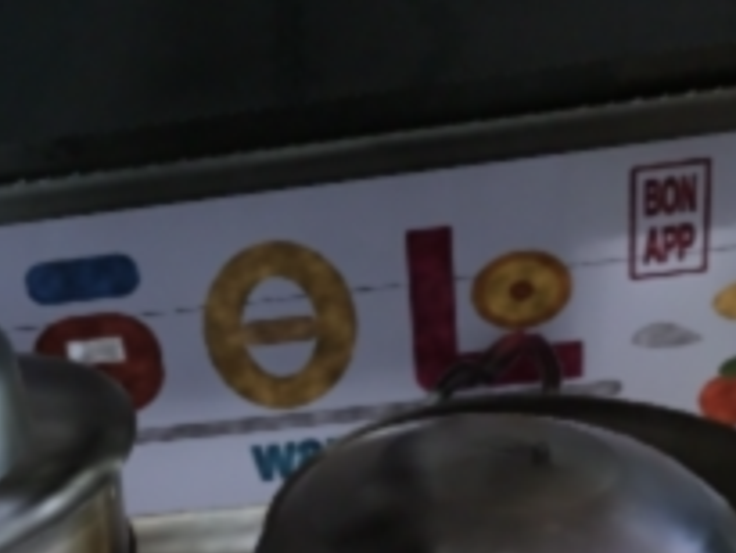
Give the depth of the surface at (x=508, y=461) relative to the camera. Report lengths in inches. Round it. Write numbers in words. twenty-eight inches
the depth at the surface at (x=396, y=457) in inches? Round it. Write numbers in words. twenty-nine inches
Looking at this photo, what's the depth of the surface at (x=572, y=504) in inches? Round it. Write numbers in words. twenty-seven inches
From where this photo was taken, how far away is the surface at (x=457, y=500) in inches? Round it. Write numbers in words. twenty-seven inches
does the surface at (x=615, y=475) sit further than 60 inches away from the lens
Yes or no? no
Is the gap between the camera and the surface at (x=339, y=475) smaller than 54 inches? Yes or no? yes
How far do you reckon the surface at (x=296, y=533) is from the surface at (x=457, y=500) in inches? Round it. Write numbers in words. four inches
